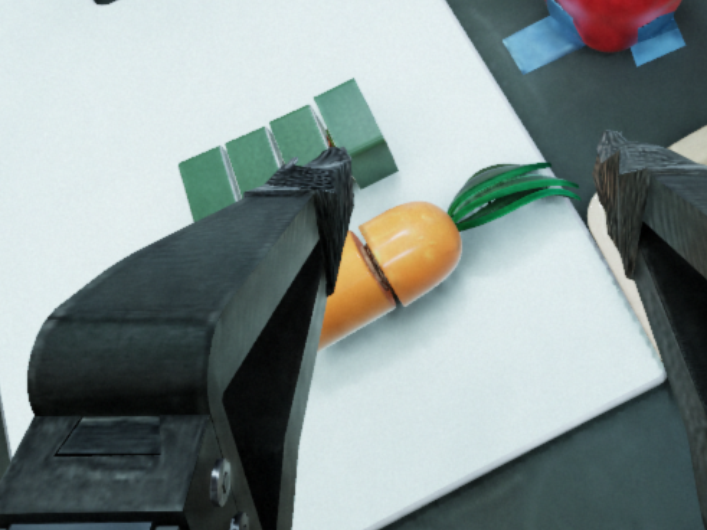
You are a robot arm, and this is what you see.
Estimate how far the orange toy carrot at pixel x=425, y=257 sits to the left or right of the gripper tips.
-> 0.7 centimetres left
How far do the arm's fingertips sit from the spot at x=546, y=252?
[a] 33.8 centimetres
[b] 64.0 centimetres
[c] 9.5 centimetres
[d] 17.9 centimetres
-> [d]
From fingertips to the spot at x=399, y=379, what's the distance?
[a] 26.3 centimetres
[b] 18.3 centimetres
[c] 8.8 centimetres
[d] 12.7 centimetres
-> [b]
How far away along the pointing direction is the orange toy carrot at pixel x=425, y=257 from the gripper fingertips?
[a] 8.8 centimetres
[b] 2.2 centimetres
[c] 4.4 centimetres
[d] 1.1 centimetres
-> [a]
